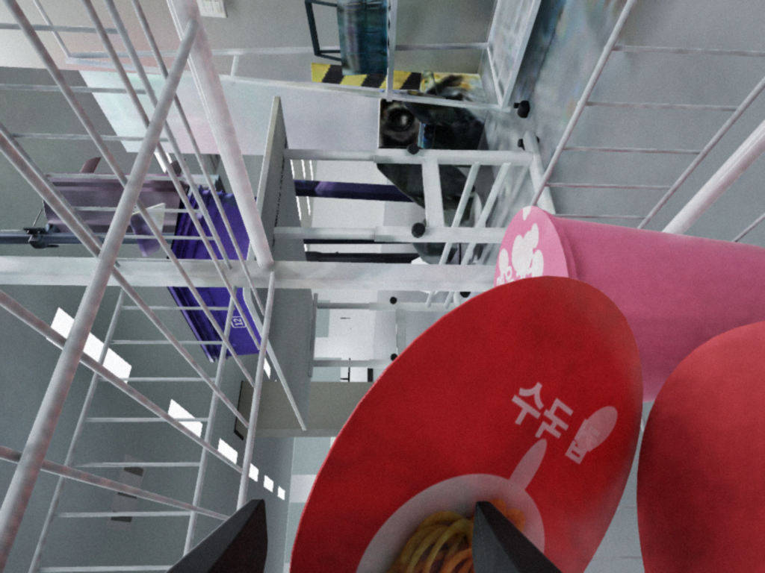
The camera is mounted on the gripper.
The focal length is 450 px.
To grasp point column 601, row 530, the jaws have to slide right.
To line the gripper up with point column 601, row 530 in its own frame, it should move 6.9 cm right and 3.0 cm down.
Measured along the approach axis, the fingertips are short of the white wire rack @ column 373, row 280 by 21.7 cm.
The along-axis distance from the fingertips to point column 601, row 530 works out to 2.8 cm.
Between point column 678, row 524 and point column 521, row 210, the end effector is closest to point column 678, row 524.
